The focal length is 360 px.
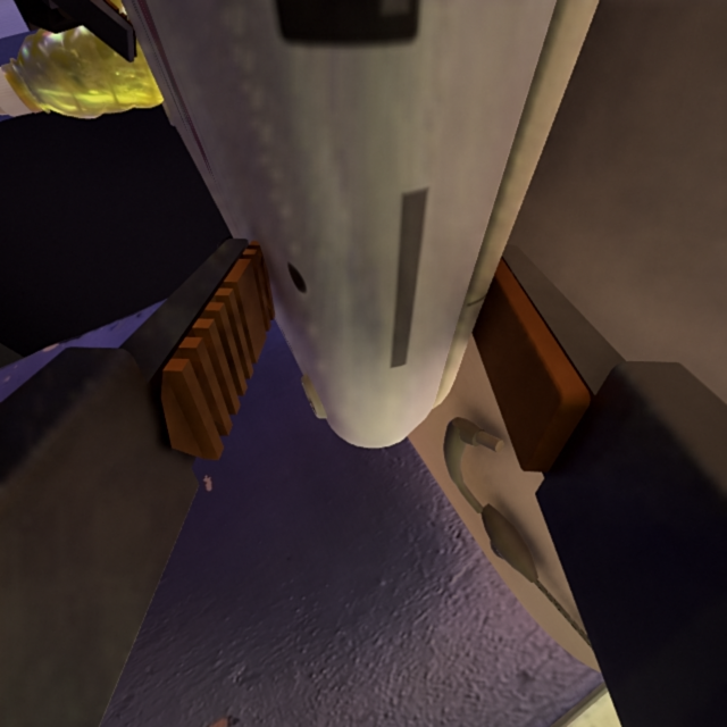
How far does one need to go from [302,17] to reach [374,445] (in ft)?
0.238

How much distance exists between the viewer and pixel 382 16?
0.071ft

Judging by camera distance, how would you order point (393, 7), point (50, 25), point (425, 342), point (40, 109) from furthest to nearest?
point (40, 109)
point (50, 25)
point (425, 342)
point (393, 7)

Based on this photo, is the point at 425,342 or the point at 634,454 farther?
the point at 425,342

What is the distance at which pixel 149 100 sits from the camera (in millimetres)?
338

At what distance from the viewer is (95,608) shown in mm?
30

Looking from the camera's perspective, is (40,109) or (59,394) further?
(40,109)

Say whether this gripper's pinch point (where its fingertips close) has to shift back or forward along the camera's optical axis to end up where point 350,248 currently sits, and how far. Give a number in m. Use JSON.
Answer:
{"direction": "back", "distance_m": 0.035}

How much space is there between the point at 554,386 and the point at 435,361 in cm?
2.5

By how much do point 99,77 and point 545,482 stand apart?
1.477 ft

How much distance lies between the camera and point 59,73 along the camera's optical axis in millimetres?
298

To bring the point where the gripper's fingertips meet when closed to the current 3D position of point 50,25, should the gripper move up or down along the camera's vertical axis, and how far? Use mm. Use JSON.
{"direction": "up", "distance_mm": 175}

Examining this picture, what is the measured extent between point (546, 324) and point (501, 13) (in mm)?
32

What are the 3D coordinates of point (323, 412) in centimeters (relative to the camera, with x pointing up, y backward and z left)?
(-1.2, -8.7, 1.0)

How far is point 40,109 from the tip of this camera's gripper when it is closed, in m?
0.441

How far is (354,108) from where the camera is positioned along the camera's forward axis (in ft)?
0.085

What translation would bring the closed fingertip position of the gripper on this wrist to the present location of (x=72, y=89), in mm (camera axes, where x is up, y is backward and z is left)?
(221, -237, 254)

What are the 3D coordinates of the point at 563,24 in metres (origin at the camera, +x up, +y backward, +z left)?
(0.029, -0.030, -0.017)

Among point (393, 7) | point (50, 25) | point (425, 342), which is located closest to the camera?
point (393, 7)

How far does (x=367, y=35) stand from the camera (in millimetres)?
23

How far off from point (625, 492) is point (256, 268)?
2.32 inches

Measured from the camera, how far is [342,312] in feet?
0.146

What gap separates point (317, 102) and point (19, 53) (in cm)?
45.8

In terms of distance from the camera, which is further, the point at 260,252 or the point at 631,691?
the point at 260,252

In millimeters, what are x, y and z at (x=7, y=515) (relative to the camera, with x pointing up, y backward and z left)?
(-10, -23, 23)

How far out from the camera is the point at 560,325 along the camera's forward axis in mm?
46

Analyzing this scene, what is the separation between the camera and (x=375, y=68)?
0.078ft
